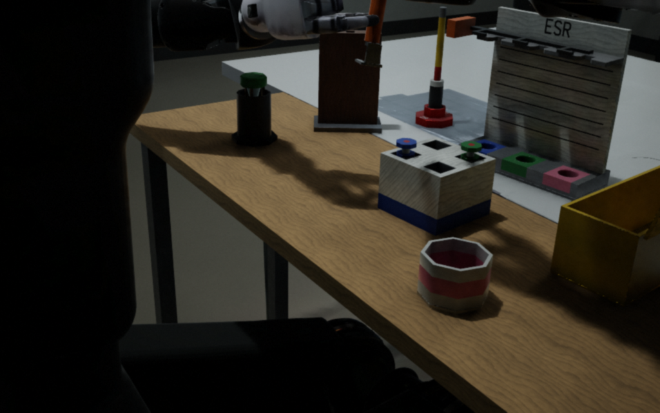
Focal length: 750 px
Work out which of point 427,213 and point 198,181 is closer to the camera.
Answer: Point 427,213.
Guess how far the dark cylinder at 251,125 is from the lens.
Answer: Approximately 1.031 m.
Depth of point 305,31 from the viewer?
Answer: Approximately 0.804 m.
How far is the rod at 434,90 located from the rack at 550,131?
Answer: Approximately 0.224 m.
